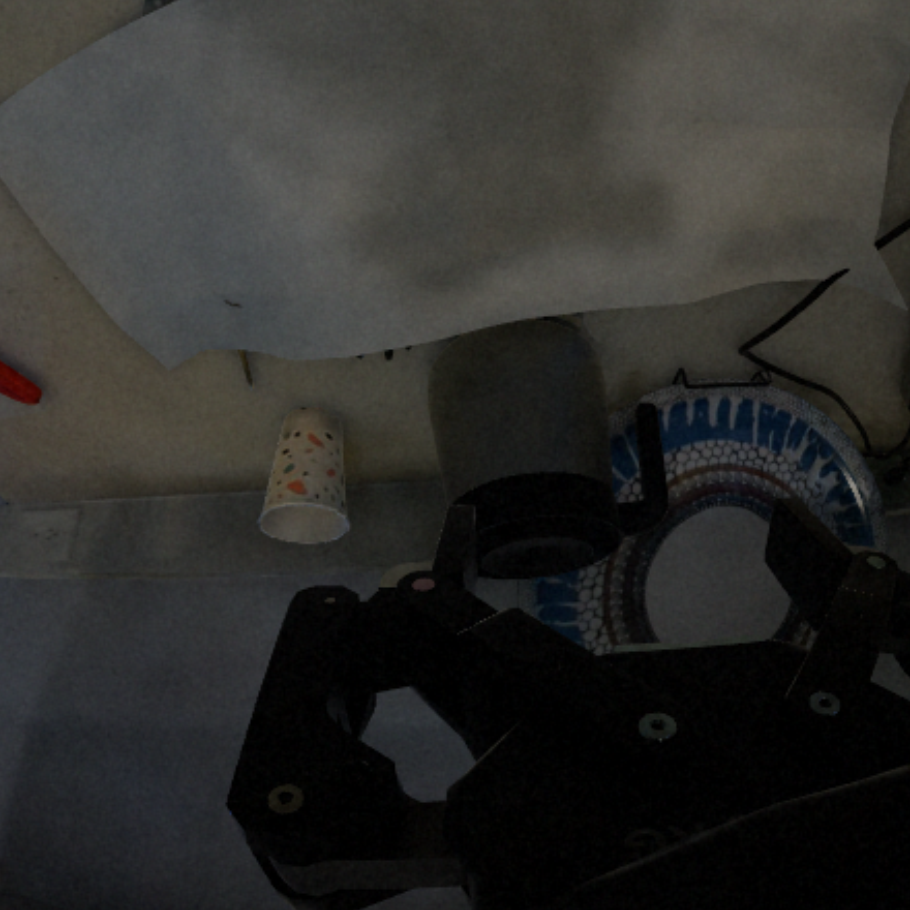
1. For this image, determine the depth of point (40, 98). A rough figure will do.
approx. 21 centimetres
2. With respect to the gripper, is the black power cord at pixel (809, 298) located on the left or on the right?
right
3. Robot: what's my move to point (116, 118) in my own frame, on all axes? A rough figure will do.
27 centimetres left, 18 centimetres up and 15 centimetres forward
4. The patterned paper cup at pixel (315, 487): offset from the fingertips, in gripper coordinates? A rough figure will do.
20 centimetres left, 12 centimetres down and 29 centimetres forward
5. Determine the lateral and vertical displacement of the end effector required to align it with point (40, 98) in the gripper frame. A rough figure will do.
32 centimetres left and 20 centimetres up
